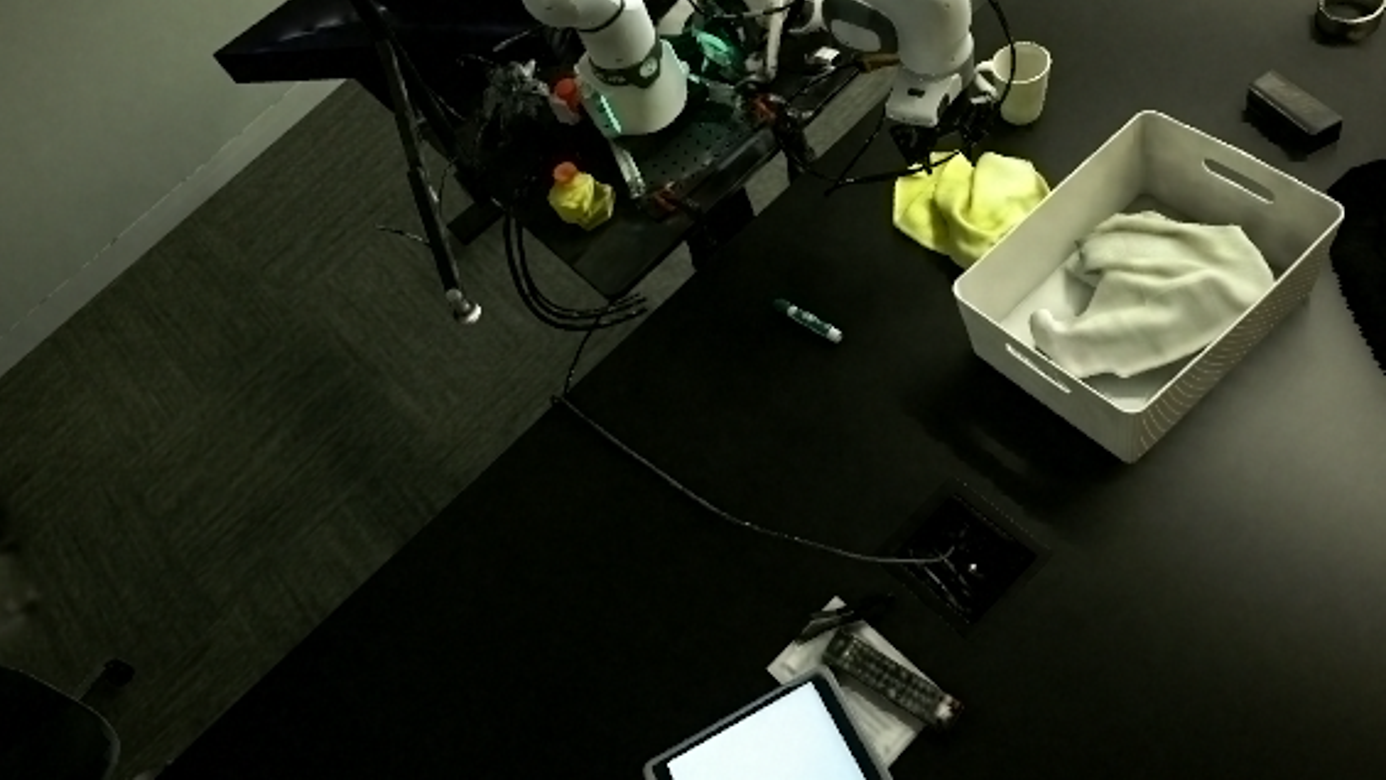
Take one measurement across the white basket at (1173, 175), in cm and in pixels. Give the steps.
Actual size ≈ 40.8 cm
Opposite edges: (1025, 392), (1261, 162)
Apparent size = √((1261 - 1025)² + (392 - 162)²) = 330 px
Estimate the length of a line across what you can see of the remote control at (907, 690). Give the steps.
Actual size ≈ 17.5 cm
Opposite edges: (829, 641), (956, 721)
Apparent size = √((956 - 829)² + (721 - 641)²) = 150 px
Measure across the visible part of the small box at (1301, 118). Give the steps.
Actual size ≈ 13.6 cm
Opposite edges: (1251, 83), (1334, 142)
Apparent size = √((1334 - 1251)² + (142 - 83)²) = 102 px
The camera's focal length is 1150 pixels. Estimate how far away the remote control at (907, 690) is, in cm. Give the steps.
Distance = focal length · actual size / apparent size = 1150 · 17.5 / 150 = 134.2 cm
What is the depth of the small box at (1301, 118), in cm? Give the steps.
Distance = focal length · actual size / apparent size = 1150 · 13.6 / 102 = 153.3 cm
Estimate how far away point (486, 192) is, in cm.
203.1
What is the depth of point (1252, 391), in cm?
147.1
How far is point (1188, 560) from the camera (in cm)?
139.2
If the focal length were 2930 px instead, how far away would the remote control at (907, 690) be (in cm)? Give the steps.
Distance = focal length · actual size / apparent size = 2930 · 17.5 / 150 = 341.8 cm
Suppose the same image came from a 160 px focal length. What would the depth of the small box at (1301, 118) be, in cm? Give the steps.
Distance = focal length · actual size / apparent size = 160 · 13.6 / 102 = 21.3 cm
